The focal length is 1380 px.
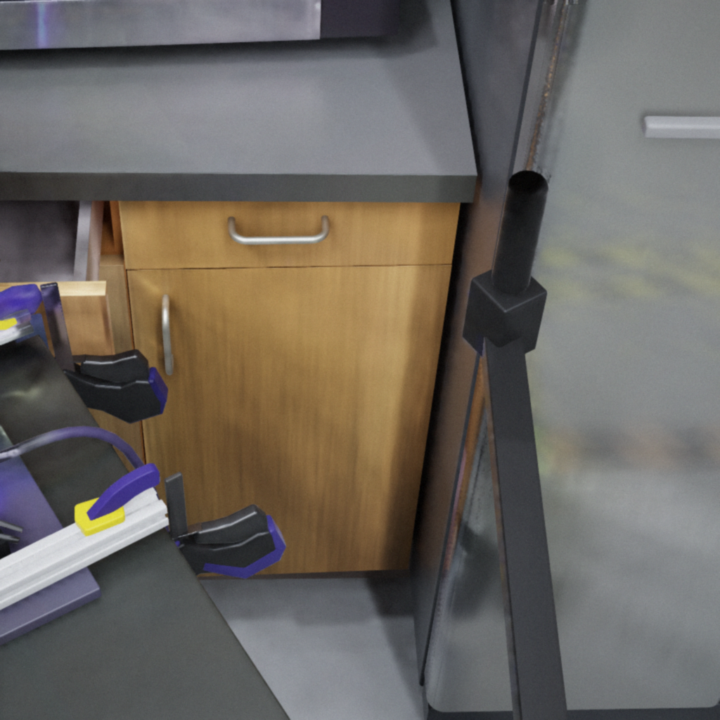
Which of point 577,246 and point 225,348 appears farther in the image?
point 225,348

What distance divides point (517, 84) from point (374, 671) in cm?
103.2

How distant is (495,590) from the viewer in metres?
1.585

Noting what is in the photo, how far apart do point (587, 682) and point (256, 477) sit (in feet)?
1.636

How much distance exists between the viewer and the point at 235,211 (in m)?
1.403

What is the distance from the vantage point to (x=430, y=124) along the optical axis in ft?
4.570

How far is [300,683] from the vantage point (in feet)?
6.319

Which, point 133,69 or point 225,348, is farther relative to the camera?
point 225,348

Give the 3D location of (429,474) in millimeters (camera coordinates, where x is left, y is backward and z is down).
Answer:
(-90, -1792, 149)

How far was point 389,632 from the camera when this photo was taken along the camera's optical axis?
1.987 meters

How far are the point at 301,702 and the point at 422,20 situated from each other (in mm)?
947

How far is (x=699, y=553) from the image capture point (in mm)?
1546

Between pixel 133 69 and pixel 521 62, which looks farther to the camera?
pixel 133 69

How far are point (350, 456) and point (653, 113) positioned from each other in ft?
2.512

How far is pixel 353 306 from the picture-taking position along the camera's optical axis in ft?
4.994

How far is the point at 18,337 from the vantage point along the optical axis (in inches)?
48.37

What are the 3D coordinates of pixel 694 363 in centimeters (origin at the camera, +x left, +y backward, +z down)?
(-31.5, -129.7, 0.3)

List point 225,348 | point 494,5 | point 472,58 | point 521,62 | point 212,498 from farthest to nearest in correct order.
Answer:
point 212,498 → point 225,348 → point 472,58 → point 494,5 → point 521,62

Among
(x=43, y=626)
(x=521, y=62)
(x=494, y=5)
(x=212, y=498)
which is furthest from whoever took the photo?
(x=212, y=498)

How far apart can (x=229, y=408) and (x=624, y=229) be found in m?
0.630

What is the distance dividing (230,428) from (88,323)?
402 mm

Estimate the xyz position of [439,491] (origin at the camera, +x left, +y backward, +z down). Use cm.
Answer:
(-9.8, -168.6, 16.2)

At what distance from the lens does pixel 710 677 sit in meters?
1.766
